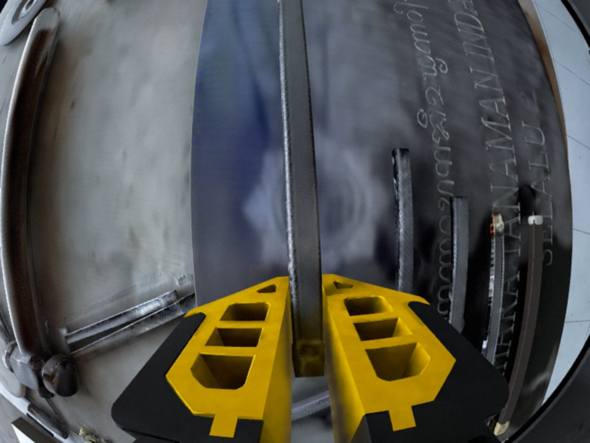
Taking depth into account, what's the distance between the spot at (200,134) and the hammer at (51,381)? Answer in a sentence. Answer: The straight-line distance between the spot at (200,134) and the hammer at (51,381) is 0.179m.
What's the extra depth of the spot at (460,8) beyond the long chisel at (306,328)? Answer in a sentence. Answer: Taking the long chisel at (306,328) as the reference, the spot at (460,8) is farther away by 0.034m.
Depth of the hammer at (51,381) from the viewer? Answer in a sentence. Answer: Measured from the camera, the hammer at (51,381) is 0.107m away.
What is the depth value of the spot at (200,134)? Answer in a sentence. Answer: The spot at (200,134) appears at a camera distance of 0.110m.
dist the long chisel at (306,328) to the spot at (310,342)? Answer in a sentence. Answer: The straight-line distance between the long chisel at (306,328) and the spot at (310,342) is 0.004m.
